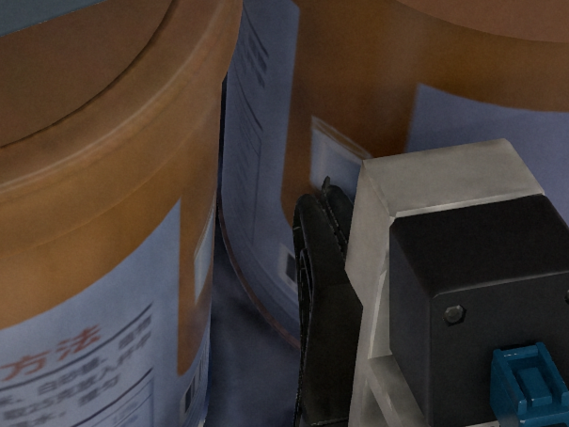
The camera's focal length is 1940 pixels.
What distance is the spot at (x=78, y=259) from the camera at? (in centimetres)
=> 37.0 cm
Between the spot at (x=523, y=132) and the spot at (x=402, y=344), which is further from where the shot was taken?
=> the spot at (x=523, y=132)
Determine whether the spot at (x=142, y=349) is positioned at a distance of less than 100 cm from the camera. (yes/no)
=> yes
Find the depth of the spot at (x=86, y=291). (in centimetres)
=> 38.2 cm
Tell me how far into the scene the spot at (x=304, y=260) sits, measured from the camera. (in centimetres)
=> 44.7 cm
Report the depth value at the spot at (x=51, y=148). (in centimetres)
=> 33.7 cm
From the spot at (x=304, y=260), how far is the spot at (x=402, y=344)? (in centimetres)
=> 11.0 cm
